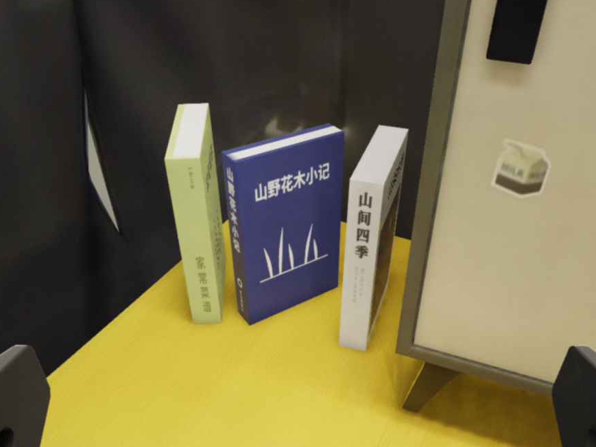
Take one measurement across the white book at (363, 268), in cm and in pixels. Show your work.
Real size ≈ 29.2 cm
Edge pixels: (353, 348), (383, 125)
Apparent size = sqrt((383 - 353)^2 + (348 - 125)^2) = 225 px
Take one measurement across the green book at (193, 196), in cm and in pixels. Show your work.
Real size ≈ 29.8 cm
Edge pixels: (183, 104), (208, 323)
Apparent size = sqrt((208 - 183)^2 + (323 - 104)^2) = 220 px
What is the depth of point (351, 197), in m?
0.645
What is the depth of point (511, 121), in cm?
44.0
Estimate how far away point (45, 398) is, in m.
0.114
